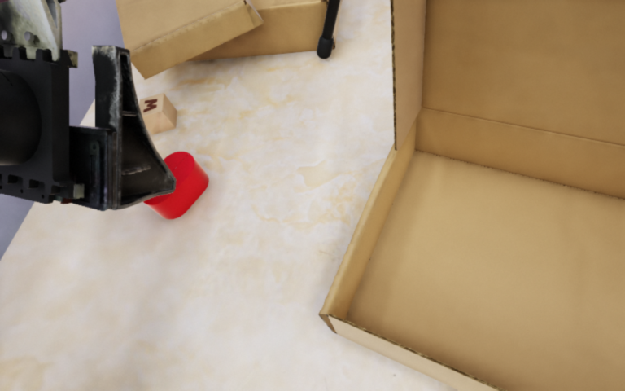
estimated depth of the black music stand at (325,48) ... 420 millimeters.
the wooden letter cube at (164,118) camera range ... 417 millimeters.
measured depth of the spot at pixel (222,307) ... 313 millimeters.
camera-nearest of the spot at pixel (408,63) and the spot at pixel (603,283) ... The spot at pixel (408,63).
range the wooden letter cube at (164,118) to the spot at pixel (368,43) ... 253 millimeters.
lens-to-spot at pixel (63,173) distance ... 223 millimeters.
